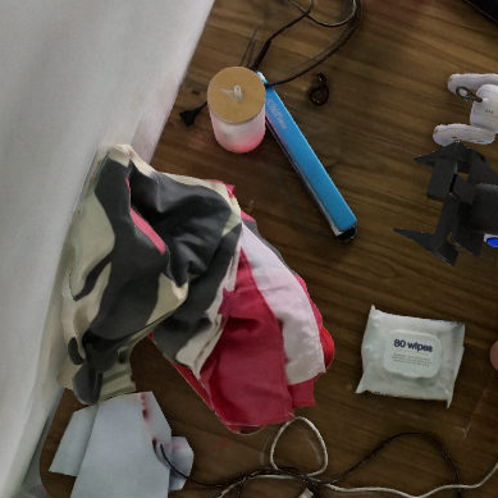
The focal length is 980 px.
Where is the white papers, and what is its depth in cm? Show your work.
Position in the image: (127, 473)
Edge pixels: (59, 446), (189, 446)
Size in pixels = 189 - 59 = 130 px
Physical size ~ 16.8 cm
Distance from the camera = focal length * physical size / size in pixels = 980 * 16.8 / 130 = 126.6 cm
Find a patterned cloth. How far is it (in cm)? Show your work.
Position in the image: (210, 249)
Edge pixels: (66, 269), (314, 303)
Size in pixels = sqrt((314 - 66)**2 + (303 - 269)**2) = 250 px
Physical size ~ 30.7 cm
Distance from the camera = focal length * physical size / size in pixels = 980 * 30.7 / 250 = 120.3 cm
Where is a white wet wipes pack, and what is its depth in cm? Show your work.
Position in the image: (430, 351)
Edge pixels: (361, 348), (459, 367)
Size in pixels = sqrt((459 - 361)**2 + (367 - 348)**2) = 100 px
Physical size ~ 13.6 cm
Distance from the camera = focal length * physical size / size in pixels = 980 * 13.6 / 100 = 133.3 cm
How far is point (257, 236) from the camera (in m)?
1.28
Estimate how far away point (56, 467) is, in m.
1.28
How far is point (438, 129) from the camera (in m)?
1.40
